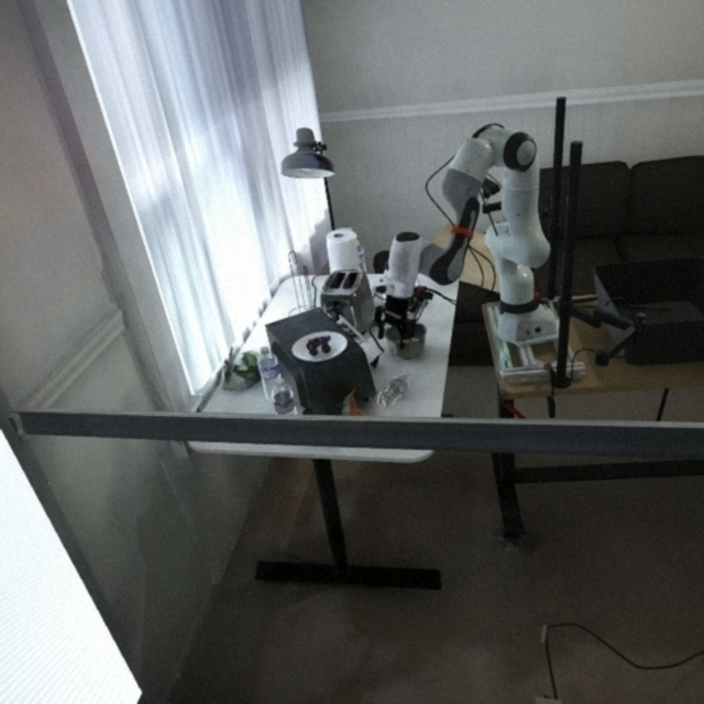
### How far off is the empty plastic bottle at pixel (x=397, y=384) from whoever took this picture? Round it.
7 feet

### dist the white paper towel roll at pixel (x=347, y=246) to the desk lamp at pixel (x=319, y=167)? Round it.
1 foot

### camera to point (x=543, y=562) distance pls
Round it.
8 feet

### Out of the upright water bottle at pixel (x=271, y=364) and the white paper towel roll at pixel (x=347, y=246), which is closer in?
the upright water bottle

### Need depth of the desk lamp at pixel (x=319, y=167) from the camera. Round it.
8 feet

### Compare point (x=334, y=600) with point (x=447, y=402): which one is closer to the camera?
point (x=334, y=600)

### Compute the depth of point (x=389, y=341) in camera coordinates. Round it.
7 feet

